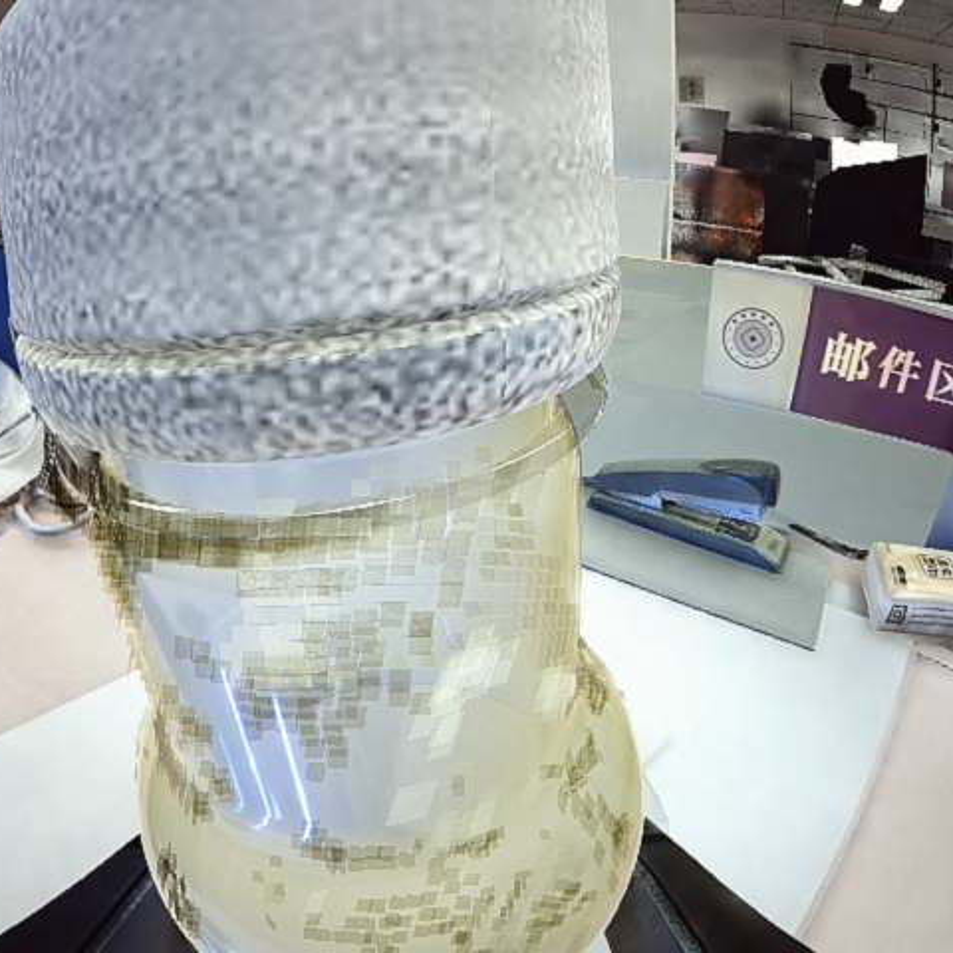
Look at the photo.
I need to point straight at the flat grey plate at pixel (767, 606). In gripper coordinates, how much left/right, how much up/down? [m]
right: 0.191, down: 0.079
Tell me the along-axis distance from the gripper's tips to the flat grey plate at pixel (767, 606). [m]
0.200
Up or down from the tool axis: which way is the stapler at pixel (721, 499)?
down
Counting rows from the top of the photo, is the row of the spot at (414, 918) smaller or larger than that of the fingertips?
larger
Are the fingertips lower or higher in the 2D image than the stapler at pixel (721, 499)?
lower
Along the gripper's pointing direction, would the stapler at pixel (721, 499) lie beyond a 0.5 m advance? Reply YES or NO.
NO
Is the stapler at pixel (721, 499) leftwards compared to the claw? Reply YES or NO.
NO
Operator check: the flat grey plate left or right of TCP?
right
